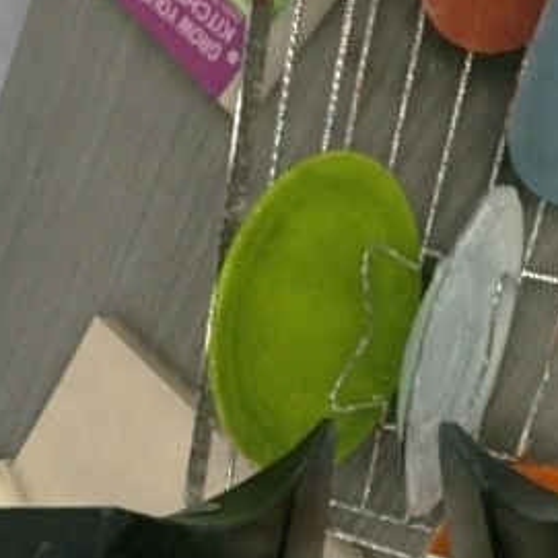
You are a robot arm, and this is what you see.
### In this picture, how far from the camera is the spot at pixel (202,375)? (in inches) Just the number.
7.6

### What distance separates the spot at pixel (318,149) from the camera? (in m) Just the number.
0.309

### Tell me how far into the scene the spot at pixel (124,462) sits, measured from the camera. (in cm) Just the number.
33.5

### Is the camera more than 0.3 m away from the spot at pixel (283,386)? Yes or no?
no

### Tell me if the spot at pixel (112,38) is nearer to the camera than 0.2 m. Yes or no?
no

